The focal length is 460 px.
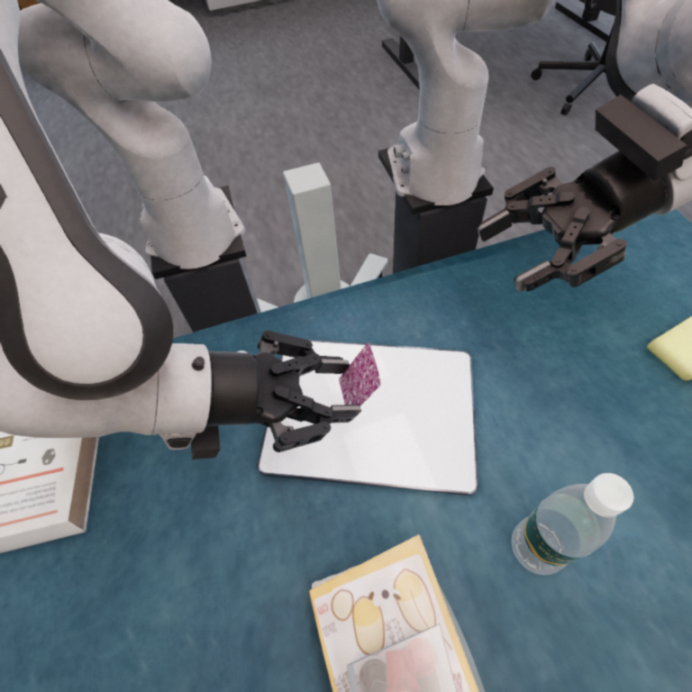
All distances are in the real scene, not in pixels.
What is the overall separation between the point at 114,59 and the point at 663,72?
59.7cm

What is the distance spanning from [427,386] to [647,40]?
0.46m

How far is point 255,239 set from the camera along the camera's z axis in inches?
76.43

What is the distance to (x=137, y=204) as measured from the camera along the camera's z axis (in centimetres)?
211.9

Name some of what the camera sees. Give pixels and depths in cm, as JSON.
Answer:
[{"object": "playing card", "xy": [358, 375], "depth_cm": 53.5}, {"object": "clear water bottle", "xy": [542, 532], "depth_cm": 45.8}]

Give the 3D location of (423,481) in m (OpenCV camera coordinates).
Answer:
(0.101, 0.177, 0.604)

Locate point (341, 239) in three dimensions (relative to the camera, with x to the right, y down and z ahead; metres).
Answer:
(-0.020, -0.441, 1.911)

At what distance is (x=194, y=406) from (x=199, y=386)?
0.02 meters

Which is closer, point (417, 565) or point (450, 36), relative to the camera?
point (417, 565)

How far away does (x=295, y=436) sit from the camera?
0.47 meters

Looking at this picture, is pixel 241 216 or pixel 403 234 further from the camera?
pixel 241 216

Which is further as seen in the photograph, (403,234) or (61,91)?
(403,234)

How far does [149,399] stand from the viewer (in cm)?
40.2

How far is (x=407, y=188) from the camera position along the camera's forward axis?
0.92 meters

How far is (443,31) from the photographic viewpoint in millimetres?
670

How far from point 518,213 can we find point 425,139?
0.37 metres

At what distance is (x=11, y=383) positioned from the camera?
0.36 metres

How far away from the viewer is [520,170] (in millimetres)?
2093
